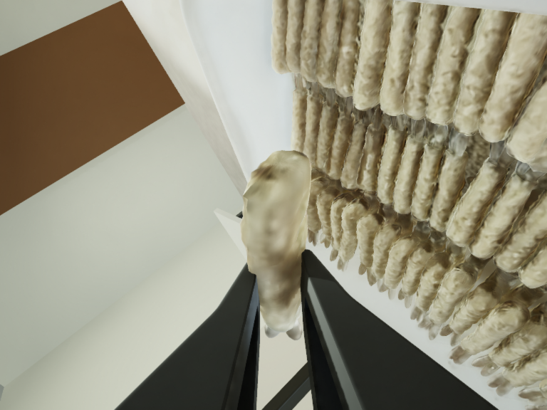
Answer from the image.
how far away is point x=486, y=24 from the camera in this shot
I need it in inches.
Point x=486, y=24 sits about 6.4 in away.
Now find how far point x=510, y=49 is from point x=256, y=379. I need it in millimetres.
173 mm
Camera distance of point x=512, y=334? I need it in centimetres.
About 24.8 cm from the camera.
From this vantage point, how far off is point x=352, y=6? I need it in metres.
0.214 m, roughly.
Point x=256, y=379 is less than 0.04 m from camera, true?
no
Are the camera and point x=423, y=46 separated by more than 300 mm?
no
